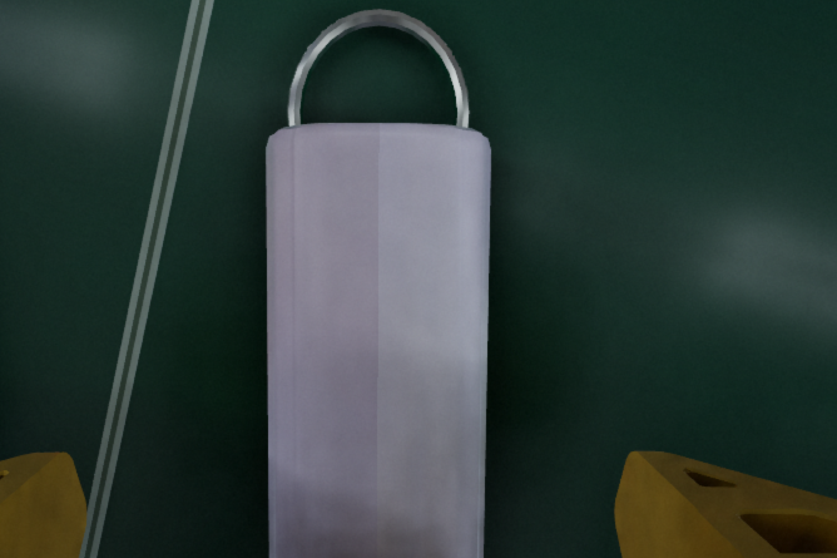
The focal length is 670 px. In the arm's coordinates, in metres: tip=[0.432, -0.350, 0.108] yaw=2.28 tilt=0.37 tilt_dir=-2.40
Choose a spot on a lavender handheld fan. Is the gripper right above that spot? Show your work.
Lavender handheld fan: at (402, 272)
Going straight down, the gripper lands at: (355, 443)
Gap right in the image ≈ 0.007 m
Gap up in the image ≈ 0.028 m
Image right, in the arm's axes = (cos(yaw), sin(yaw)) = (cos(2.28), sin(2.28)) = (-0.651, 0.759)
Image up, in the arm's axes = (-sin(yaw), cos(yaw)) = (-0.759, -0.651)
Move = gap right × image right + gap up × image up = 0.007 × (-0.651, 0.759) + 0.028 × (-0.759, -0.651) = (-0.026, -0.013) m
Target = tip + move = (0.432, -0.350) + (-0.026, -0.013) = (0.406, -0.363) m
Length of the move = √((-0.026)² + (-0.013)²) = 0.029 m
Lined up (within 0.02 m)? 0.029 ≥ 0.02, so no
